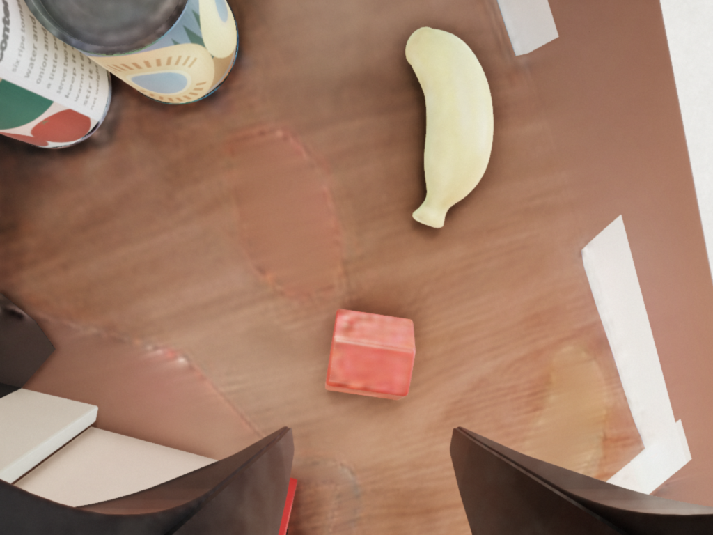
How wide is the red block, for grasping purposes, in centimetres? Round it. Answer in JSON. -> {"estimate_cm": 4}
Depth estimate for the red block, please. [centimetres] Round it. Answer in JSON. -> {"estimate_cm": 17}
